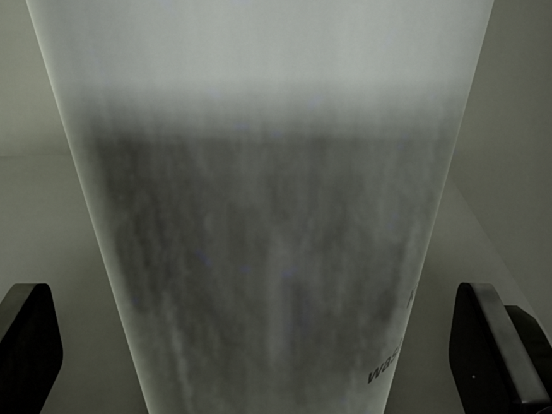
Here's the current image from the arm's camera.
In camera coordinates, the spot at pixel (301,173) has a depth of 10.2 centimeters.
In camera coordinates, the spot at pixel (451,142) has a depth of 12.1 centimeters.
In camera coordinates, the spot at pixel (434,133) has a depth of 11.2 centimeters.
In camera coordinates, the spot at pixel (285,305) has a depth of 11.7 centimeters.
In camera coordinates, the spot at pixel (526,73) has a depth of 22.9 centimeters.
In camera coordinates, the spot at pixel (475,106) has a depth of 28.2 centimeters.
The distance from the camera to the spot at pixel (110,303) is 23.0 centimeters.
